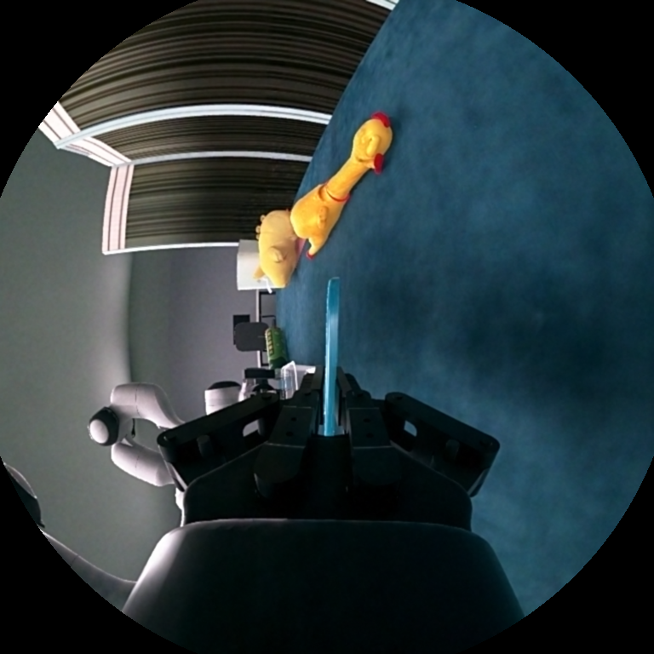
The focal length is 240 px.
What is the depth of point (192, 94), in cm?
41.7
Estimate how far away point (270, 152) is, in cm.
103.0
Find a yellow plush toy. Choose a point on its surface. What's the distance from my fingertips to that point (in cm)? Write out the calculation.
Where the fingertips would meet: pixel (329, 384), depth ≈ 15.0 cm
Yellow plush toy: pixel (279, 224), depth ≈ 56.6 cm
Forward = object depth - fingertip depth = 56.6 - 15.0 = 41.6 cm
Right of the fingertips ≈ -12.1 cm
Down from the fingertips ≈ -29.5 cm
Total distance = √(forward² + right² + down²) = √(41.6² + (-12.1)² + (-29.5)²) = 52.4 cm
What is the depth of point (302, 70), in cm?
40.2
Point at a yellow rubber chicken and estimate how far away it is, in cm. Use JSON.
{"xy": [309, 213], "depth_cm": 32.2}
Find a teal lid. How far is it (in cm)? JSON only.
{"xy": [331, 354], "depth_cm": 12.8}
